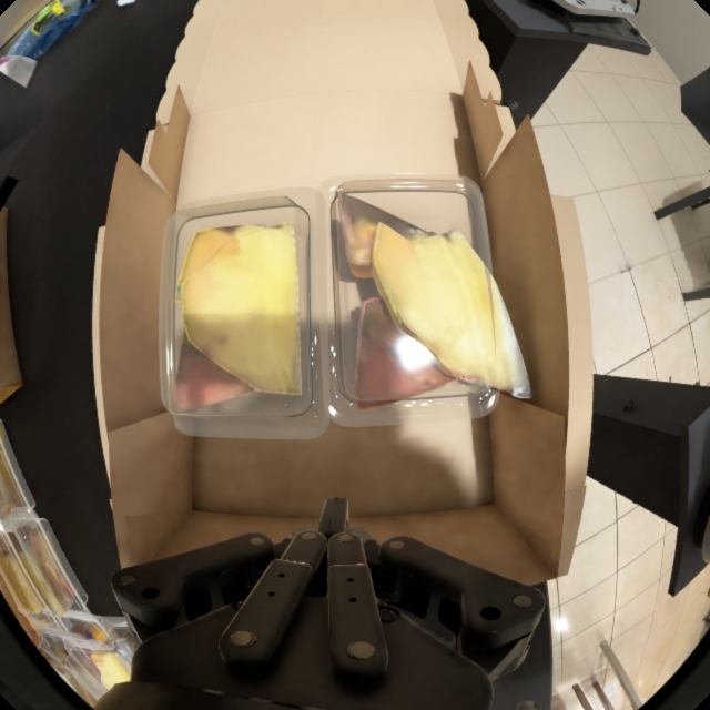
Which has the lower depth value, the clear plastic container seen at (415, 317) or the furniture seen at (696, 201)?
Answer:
the clear plastic container
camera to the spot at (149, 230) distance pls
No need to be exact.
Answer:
16 cm
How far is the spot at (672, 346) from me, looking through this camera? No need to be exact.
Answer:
99 cm
